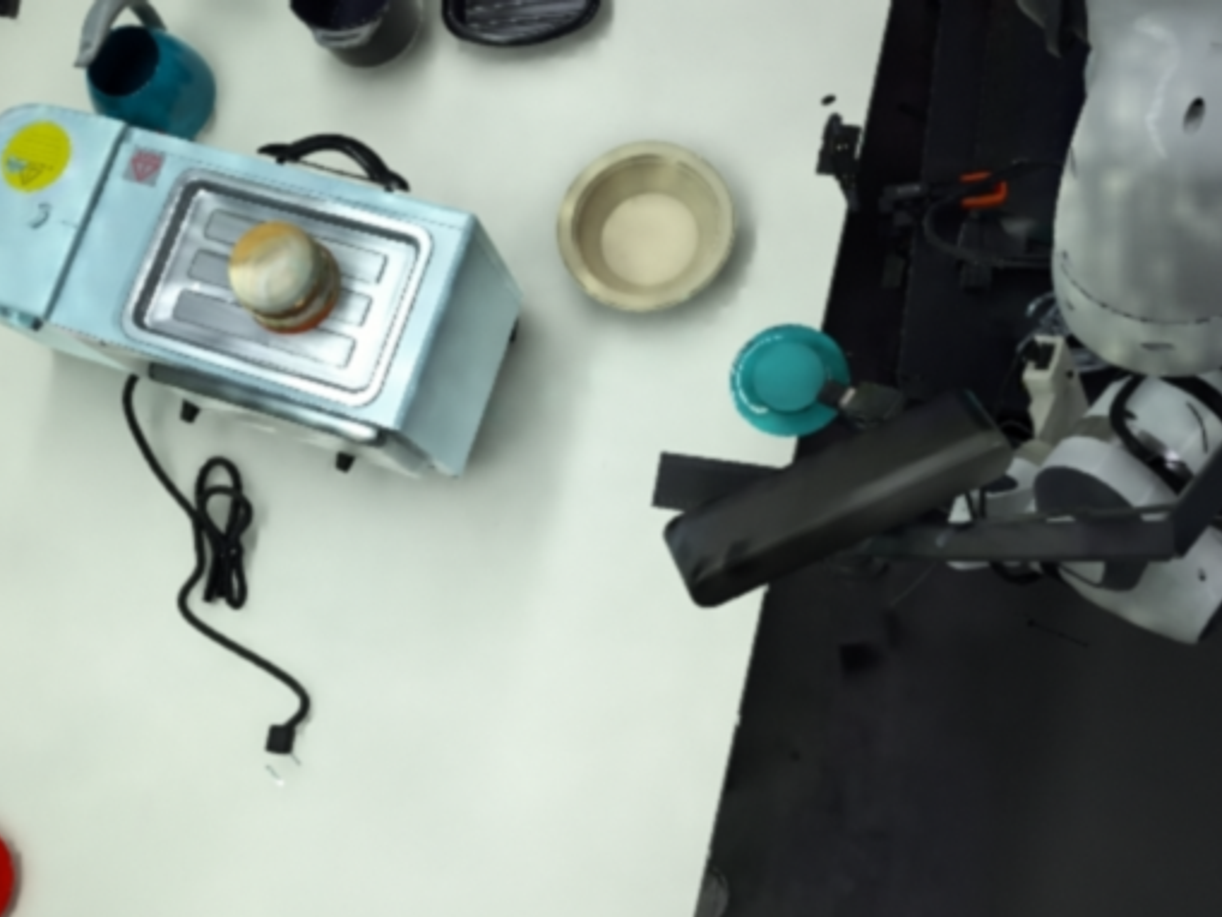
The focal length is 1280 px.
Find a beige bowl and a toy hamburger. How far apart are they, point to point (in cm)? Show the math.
Beige bowl: pixel (615, 226), depth ≈ 117.0 cm
Toy hamburger: pixel (277, 279), depth ≈ 93.7 cm
Gap in the image plane ≈ 27.0 cm
Depth gap = 117.0 − 93.7 = 23.3 cm
Straight-line distance = √(gap in the image plane² + depth gap²) = √(27.0² + 23.3²) = 35.7 cm
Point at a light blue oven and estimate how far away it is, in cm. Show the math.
Pixel: (73, 260)
Edges: (177, 395), (278, 144)
Size in the image = √((278 − 177)² + (395 − 144)²) = 271 px
True size ≈ 21.9 cm
Depth = focal length × true size ÷ size in the image = 1280 × 21.9 ÷ 271 = 103.4 cm
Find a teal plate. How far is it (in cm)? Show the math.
Pixel: (798, 354)
Edges: (789, 324), (789, 436)
Size in the image = 436 − 324 = 112 px
True size ≈ 10.0 cm
Depth = focal length × true size ÷ size in the image = 1280 × 10.0 ÷ 112 = 114.3 cm
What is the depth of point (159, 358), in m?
1.009
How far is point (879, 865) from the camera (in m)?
1.741
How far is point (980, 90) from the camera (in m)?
1.181
